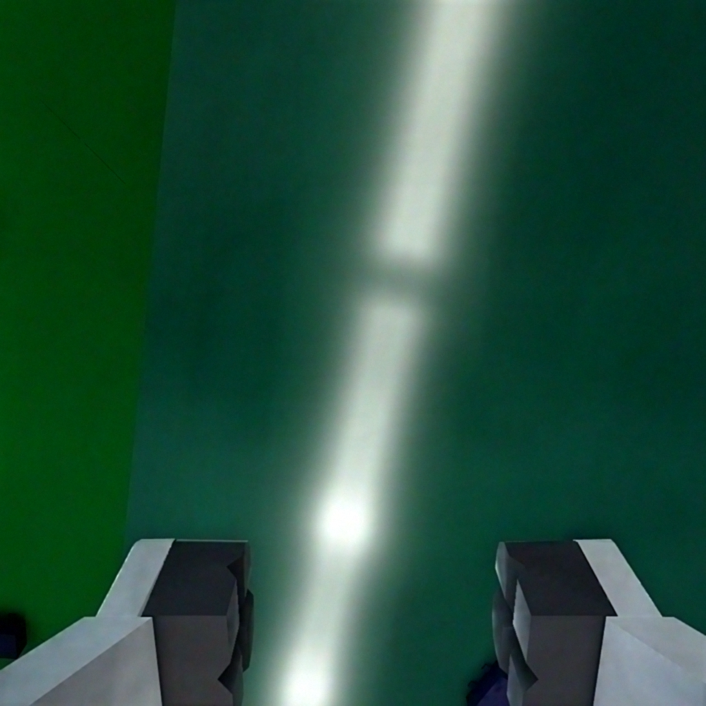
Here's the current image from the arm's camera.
### Looking at this photo, what's the depth of the surface at <334, 593>? Roughly is fine.
13 cm

### From the camera's viewpoint, is the surface at <491, 691> closer in than the surface at <583, 18>? Yes or no?
no

### How far apart, point to point, are the surface at <583, 18> and the surface at <342, 448>? Roughly is fine.
8 cm

### Find the distance between the surface at <422, 606> and the camera. Roughly is fine.
13 cm

